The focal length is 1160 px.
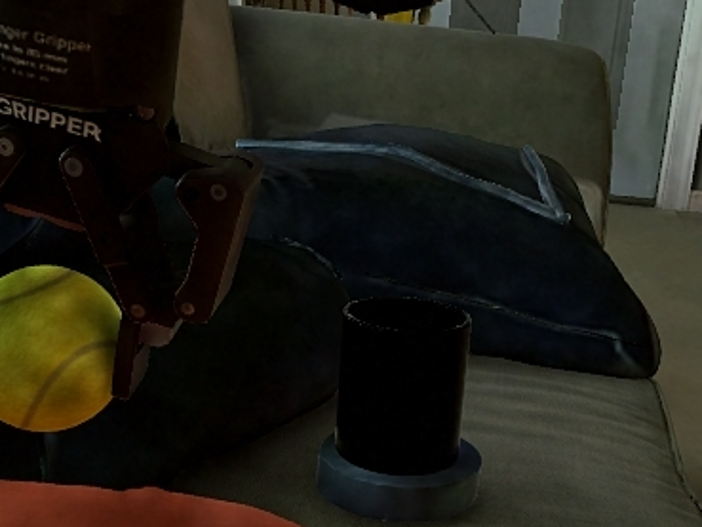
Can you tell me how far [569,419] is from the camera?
943 mm

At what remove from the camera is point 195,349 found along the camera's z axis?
757 mm

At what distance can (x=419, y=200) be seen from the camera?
3.553ft

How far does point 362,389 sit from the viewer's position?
728 millimetres

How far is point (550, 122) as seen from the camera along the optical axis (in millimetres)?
1632

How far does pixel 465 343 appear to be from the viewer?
0.734 meters

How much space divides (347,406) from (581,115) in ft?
3.262

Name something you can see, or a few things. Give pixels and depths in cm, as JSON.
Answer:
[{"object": "blue tape roll", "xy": [349, 493], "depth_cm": 73.2}, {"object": "yellow tennis ball", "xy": [18, 373], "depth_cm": 41.6}, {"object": "black mug", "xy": [421, 371], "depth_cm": 71.6}]

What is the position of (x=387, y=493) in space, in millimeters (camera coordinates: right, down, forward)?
(23, 144, 721)

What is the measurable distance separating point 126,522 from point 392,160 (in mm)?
754

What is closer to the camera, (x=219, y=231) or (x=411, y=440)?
(x=219, y=231)

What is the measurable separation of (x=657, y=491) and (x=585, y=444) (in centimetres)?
7.7

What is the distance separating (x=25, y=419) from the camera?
0.427m

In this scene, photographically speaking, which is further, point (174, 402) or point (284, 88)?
point (284, 88)

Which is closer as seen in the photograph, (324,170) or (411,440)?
(411,440)

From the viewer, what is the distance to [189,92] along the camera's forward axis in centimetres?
147.1

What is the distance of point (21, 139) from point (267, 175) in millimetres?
718

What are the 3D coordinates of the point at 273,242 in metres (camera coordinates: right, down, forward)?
(-0.066, -0.017, 0.974)
